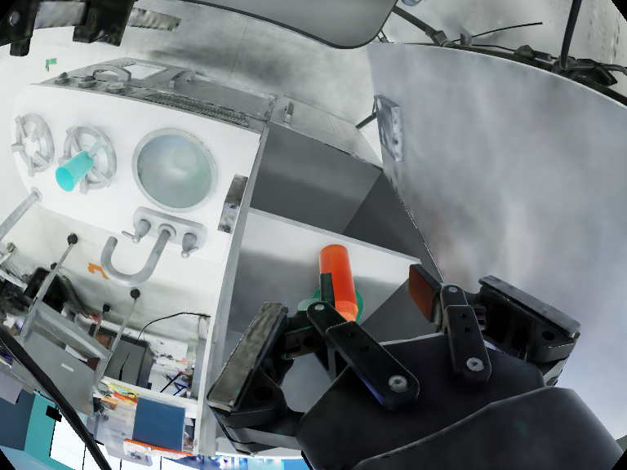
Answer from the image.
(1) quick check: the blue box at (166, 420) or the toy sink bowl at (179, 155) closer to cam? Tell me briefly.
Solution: The toy sink bowl is closer to the camera.
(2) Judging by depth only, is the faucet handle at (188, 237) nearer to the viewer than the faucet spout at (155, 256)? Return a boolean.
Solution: False
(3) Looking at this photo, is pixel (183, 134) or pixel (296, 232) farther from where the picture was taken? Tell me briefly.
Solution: My answer is pixel (183, 134).
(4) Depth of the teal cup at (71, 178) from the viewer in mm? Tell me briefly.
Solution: Depth: 310 millimetres.
